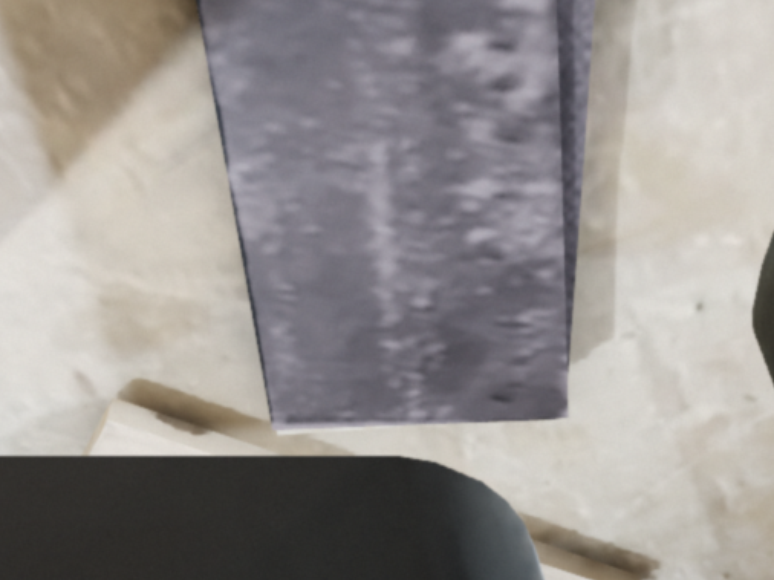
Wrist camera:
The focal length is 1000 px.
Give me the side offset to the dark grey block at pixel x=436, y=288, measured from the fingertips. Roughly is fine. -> 2 centimetres right, approximately.
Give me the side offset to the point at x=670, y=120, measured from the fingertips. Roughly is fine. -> 7 centimetres right, approximately.
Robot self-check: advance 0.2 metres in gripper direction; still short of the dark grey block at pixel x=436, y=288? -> no
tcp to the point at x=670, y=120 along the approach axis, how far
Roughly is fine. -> About 8 centimetres.
